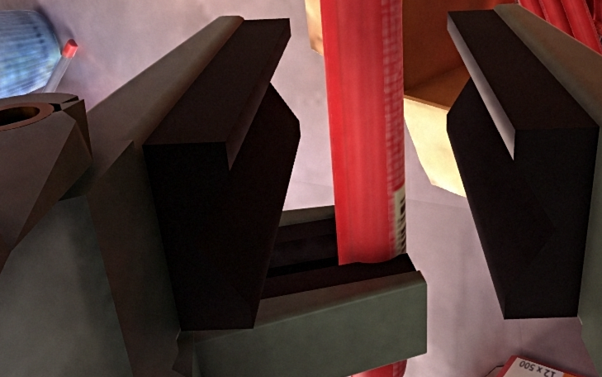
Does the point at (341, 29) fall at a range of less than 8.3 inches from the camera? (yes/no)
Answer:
yes
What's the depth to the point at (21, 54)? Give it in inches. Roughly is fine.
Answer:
55 inches
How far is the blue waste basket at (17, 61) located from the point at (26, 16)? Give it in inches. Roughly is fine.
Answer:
5 inches
